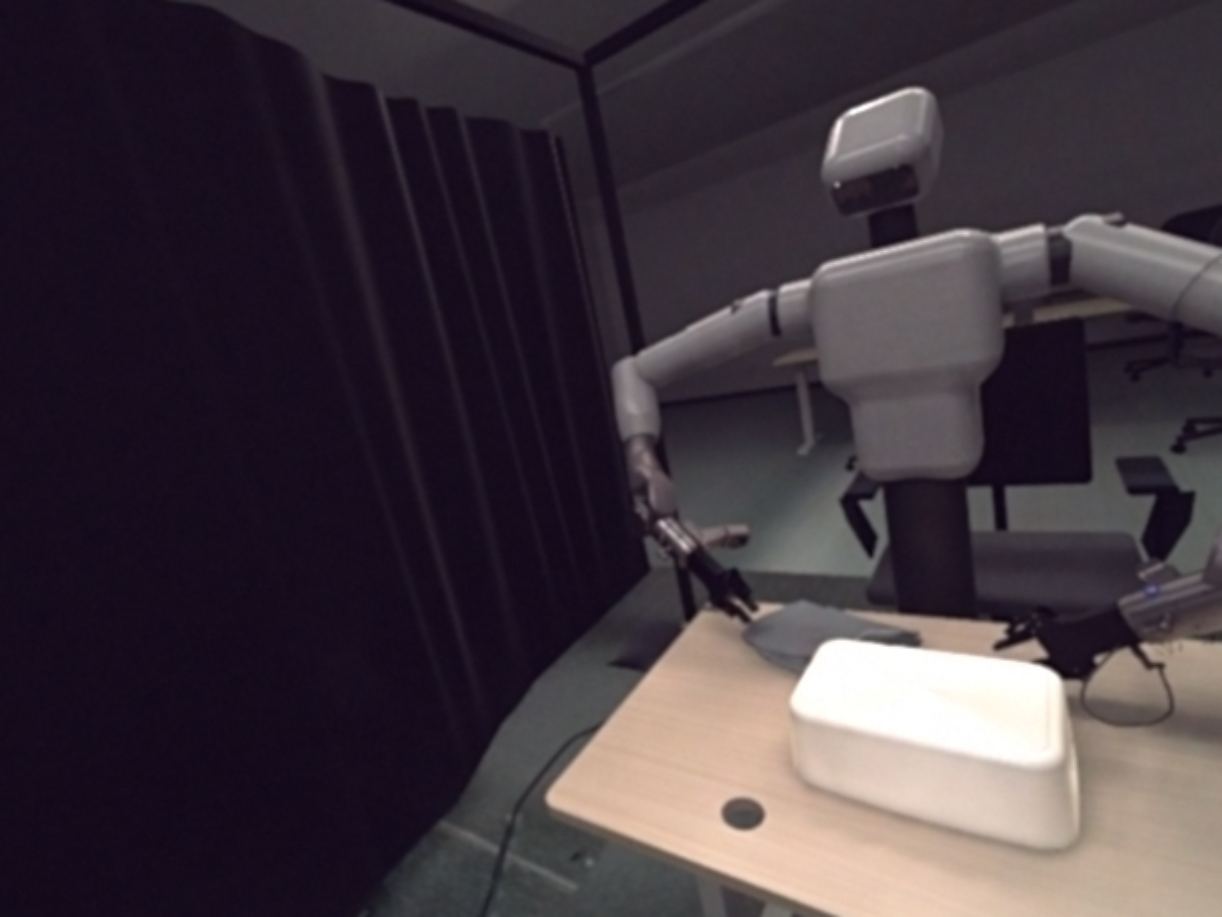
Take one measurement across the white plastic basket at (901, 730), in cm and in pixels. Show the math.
Real span ≈ 20.7 cm
Edges: (927, 821), (949, 652)
Apparent span = √((949 − 927)² + (821 − 652)²) = 170 px
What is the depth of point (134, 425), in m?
1.110
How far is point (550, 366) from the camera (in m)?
2.432
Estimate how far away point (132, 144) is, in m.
1.161
